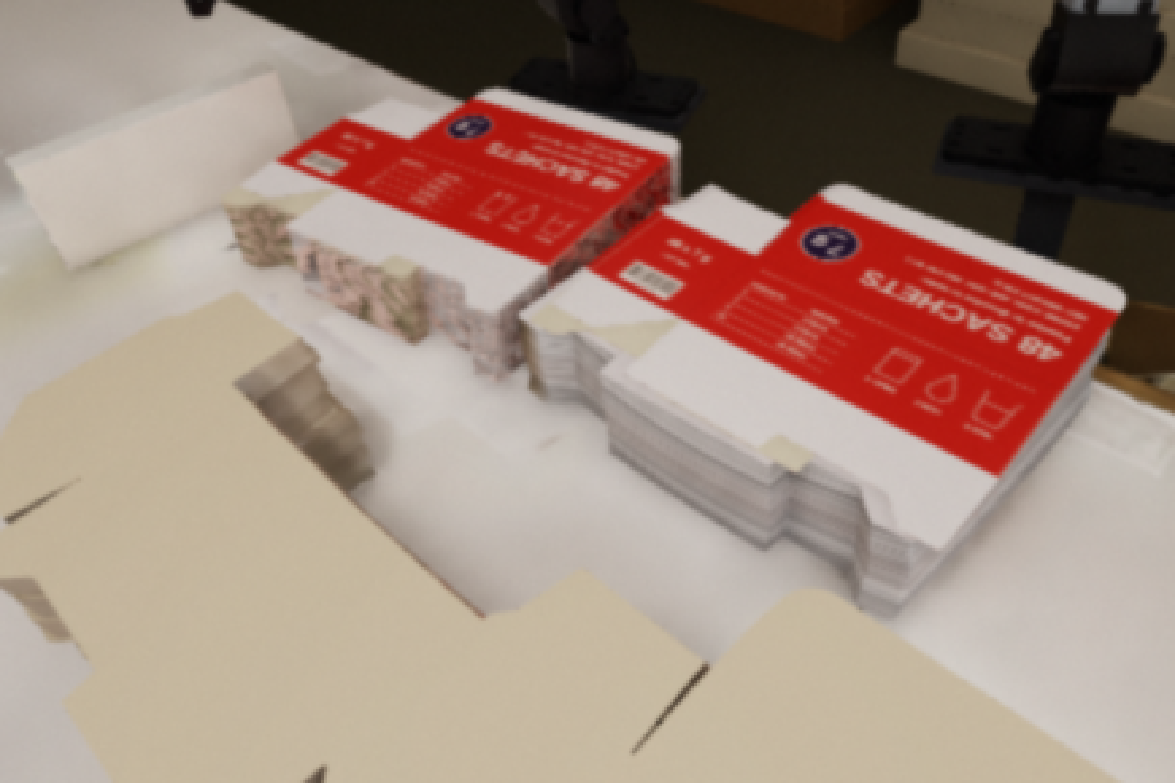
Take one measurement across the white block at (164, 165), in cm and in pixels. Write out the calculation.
Actual size ≈ 24.3 cm
Edges: (35, 215), (291, 117)
Size in pixels = √((291 - 35)² + (215 - 117)²) = 274 px
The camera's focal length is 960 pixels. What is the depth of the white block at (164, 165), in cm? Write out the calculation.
Depth = focal length · actual size / size in pixels = 960 · 24.3 / 274 = 85.1 cm
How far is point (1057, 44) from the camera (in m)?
0.774
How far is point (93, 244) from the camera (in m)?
0.884
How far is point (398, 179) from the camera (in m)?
0.824
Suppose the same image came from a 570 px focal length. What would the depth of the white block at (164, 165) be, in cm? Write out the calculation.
Depth = focal length · actual size / size in pixels = 570 · 24.3 / 274 = 50.6 cm
